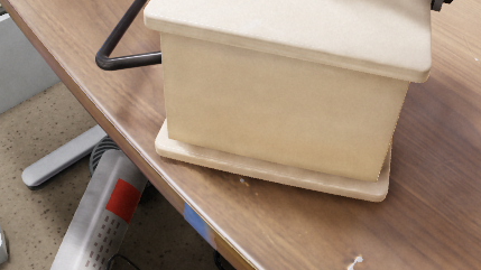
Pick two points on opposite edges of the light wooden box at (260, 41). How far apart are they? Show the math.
True span ≈ 14.6 cm
Edges: (144, 18), (429, 75)
Apparent span = √((429 - 144)² + (75 - 18)²) = 291 px
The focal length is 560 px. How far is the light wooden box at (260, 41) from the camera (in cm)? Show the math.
Distance = focal length × true span / apparent span = 560 × 14.6 / 291 = 28.1 cm
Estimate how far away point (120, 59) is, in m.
0.334
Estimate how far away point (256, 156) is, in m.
0.340
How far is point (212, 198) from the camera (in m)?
0.327
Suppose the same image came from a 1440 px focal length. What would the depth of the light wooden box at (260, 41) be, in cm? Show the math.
Distance = focal length × true span / apparent span = 1440 × 14.6 / 291 = 72.2 cm
